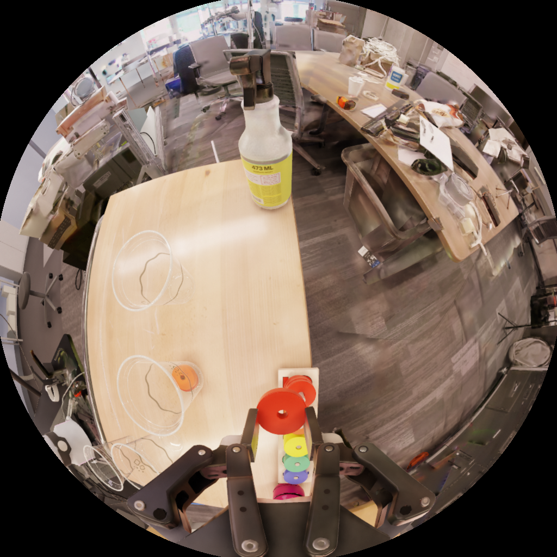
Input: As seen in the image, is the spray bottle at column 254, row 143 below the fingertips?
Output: no
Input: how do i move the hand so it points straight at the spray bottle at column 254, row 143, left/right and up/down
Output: left 2.9 centimetres and up 24.8 centimetres
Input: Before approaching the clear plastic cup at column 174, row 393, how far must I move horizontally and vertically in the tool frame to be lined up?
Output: left 15.5 centimetres and down 7.3 centimetres
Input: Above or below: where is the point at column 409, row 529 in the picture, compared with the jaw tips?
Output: below
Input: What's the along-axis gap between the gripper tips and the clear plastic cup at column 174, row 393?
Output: 10.1 centimetres
